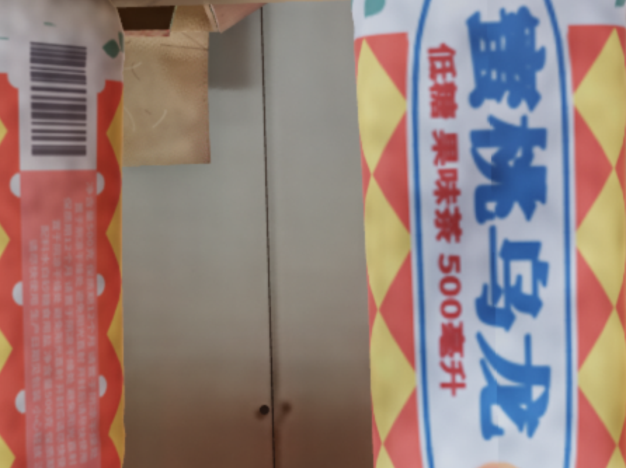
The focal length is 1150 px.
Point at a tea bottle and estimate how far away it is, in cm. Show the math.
Pixel: (539, 402)
Edges: (365, 238), (625, 237)
Size in pixels = √((625 - 365)² + (238 - 237)²) = 260 px
Actual size ≈ 5.2 cm
Depth = focal length · actual size / size in pixels = 1150 · 5.2 / 260 = 23.0 cm
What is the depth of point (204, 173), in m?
0.823
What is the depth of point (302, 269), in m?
0.822
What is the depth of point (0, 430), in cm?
28.9
